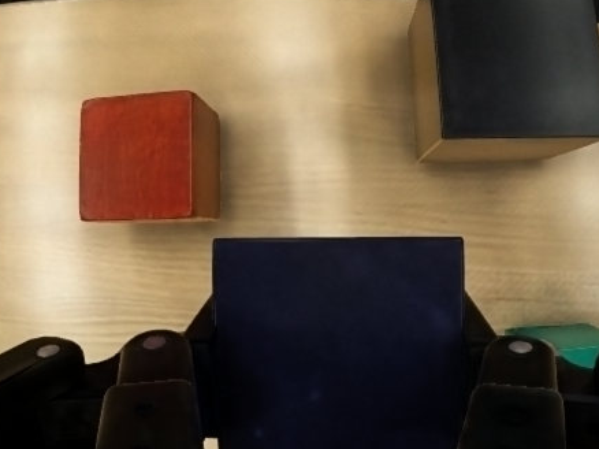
(1) Roughly how far is the black block located at (498,32) from the spot at pixel (510,301) in the actual scene? Answer in inches.
Solution: 5.0
(2) Tell me how far into the scene the black block located at (498,32) sits, measured from the camera. Answer in inches.
Solution: 6.9
(3) Please report the distance between the lens and the orange block located at (175,181). Answer in inches.
Solution: 8.1
(4) How much distance separates the camera from the spot at pixel (562,51)? Answer in inches.
Solution: 6.8
(5) Find the distance between the spot at pixel (60,318) and the camera. Answer in inches.
Solution: 10.3
